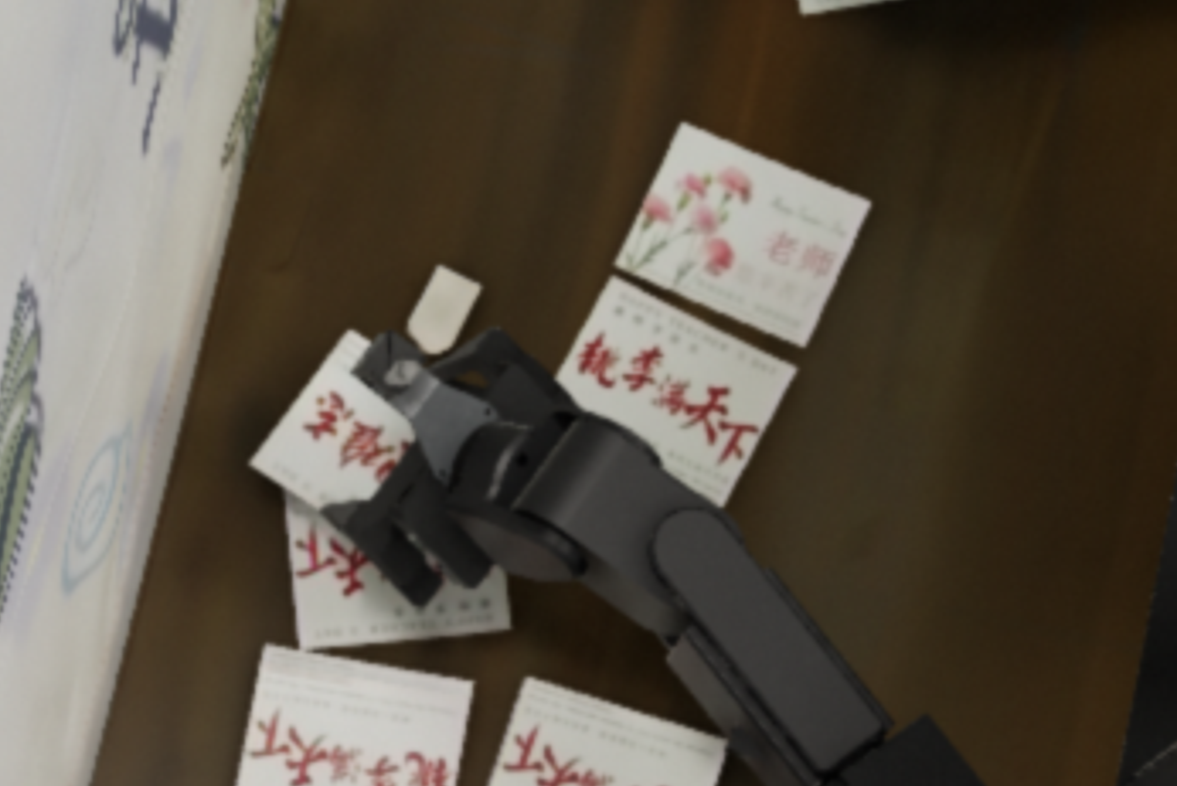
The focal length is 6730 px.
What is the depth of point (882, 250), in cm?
358.7
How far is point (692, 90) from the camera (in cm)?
361.2
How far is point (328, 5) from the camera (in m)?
3.62
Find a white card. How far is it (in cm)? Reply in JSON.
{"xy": [722, 195], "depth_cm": 359.2}
